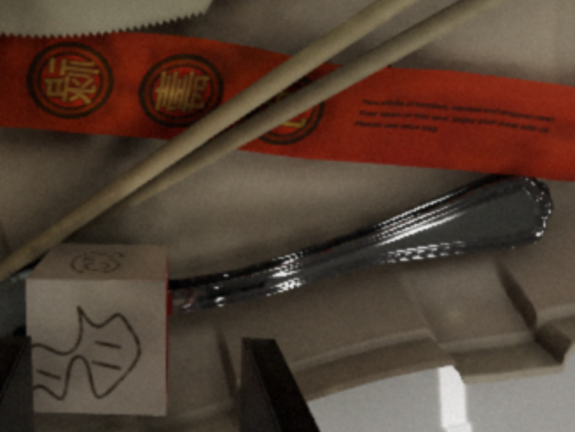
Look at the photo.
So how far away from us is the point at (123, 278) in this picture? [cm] 11.3
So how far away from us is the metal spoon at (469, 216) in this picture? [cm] 16.9
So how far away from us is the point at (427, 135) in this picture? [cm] 15.8
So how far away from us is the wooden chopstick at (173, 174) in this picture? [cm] 13.3
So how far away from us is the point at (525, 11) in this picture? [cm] 15.6
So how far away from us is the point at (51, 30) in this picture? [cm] 10.8
